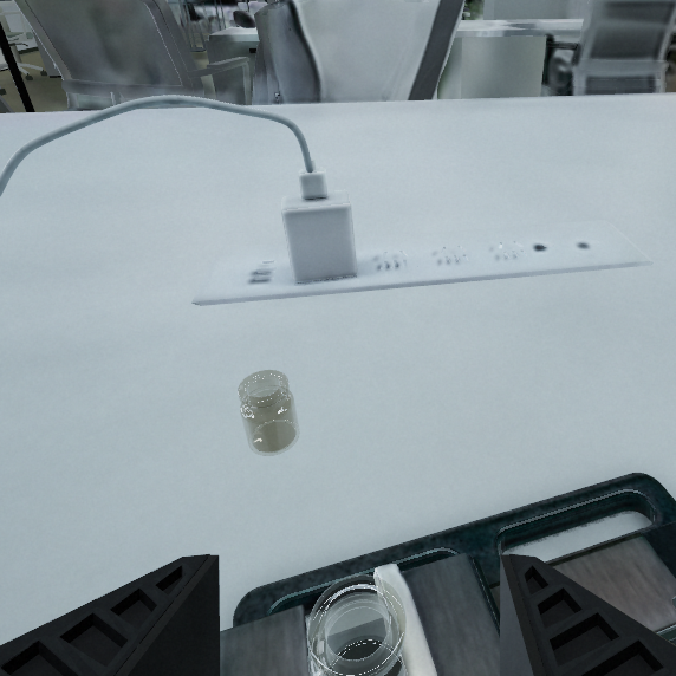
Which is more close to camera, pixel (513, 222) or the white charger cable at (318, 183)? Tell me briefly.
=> The white charger cable at (318, 183) is in front.
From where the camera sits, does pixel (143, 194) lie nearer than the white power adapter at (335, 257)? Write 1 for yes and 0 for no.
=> 0
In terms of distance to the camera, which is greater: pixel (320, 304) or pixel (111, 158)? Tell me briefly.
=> Pixel (111, 158) is the more distant one.
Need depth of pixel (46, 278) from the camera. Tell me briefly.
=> Somewhere near 370 millimetres.
